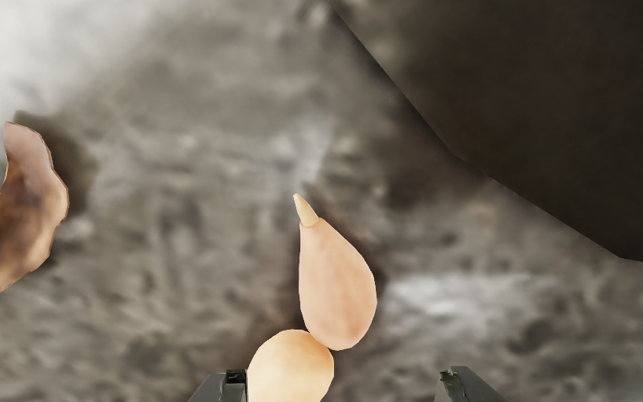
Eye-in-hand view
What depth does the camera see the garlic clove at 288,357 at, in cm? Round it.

12

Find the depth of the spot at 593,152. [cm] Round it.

11

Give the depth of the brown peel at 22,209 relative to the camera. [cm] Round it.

11

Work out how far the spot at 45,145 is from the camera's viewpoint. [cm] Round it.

11

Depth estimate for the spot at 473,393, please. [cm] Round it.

9

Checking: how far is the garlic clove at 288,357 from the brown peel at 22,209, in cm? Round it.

5

